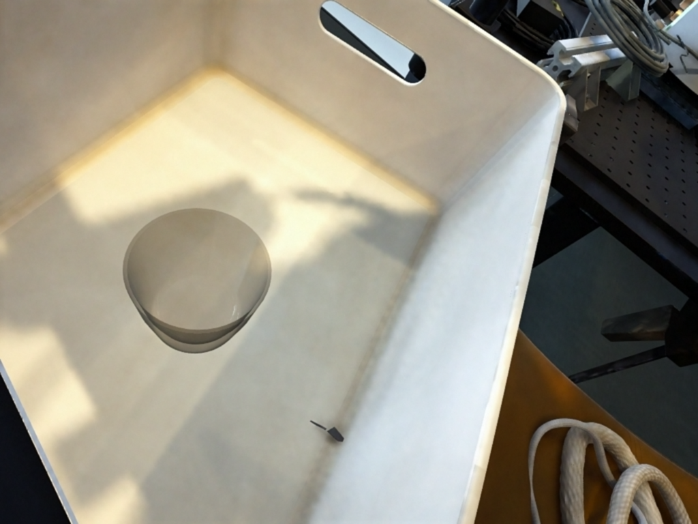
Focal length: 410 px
How much is the distance from the spot at (52, 331) to the braided white rope seen at (628, 488)? No need to be exact.
Answer: Around 45 cm
What's the distance to the spot at (522, 129) from the camera position? No need to be exact.
Answer: Around 32 cm
How far from the camera would you say the clear tumbler seen at (202, 298) is? No need to be exact.
Answer: Around 28 cm
Give me the depth of the braided white rope seen at (628, 488). No need to be exact.
Answer: Around 35 cm
What's the depth of the spot at (248, 371) in this frame? No need to be exact.
Answer: Around 28 cm
